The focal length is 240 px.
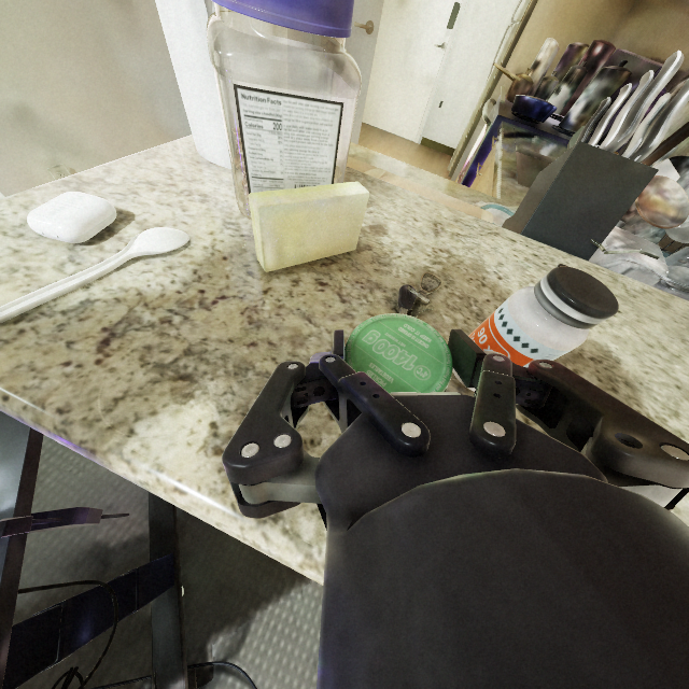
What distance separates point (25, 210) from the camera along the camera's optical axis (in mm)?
235

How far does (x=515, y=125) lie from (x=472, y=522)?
207.3 centimetres

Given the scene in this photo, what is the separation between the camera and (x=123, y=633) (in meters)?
0.703

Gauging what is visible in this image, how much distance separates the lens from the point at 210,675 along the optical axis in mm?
691

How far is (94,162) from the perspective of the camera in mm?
1175

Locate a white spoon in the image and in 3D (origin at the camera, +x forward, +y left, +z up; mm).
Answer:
(145, 241), at (224, 184, 95)

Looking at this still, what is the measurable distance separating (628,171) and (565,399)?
21.05 inches

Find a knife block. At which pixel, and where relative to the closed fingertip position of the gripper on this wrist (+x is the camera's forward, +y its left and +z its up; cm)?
(580, 184), offset (22.7, -35.5, 26.0)

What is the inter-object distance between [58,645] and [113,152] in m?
1.827

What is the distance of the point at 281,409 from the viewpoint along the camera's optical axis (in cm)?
9.2

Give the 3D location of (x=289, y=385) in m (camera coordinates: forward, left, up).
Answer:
(0.103, 0.024, -0.018)

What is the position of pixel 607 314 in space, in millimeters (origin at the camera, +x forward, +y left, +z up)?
(131, -143, 16)

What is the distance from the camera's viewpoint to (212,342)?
0.195 meters

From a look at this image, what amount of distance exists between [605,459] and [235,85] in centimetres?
31.4

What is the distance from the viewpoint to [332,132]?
233 mm

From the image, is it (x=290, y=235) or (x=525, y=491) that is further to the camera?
(x=290, y=235)

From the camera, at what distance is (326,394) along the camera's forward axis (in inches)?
4.84

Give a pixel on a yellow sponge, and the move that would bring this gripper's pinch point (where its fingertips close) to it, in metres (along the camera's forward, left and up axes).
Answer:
(323, 214), offset (0.058, 0.056, 0.120)

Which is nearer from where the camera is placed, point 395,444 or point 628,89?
point 395,444

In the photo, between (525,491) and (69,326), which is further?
(69,326)

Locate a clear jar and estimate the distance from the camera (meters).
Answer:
(305, 87), 0.201 meters
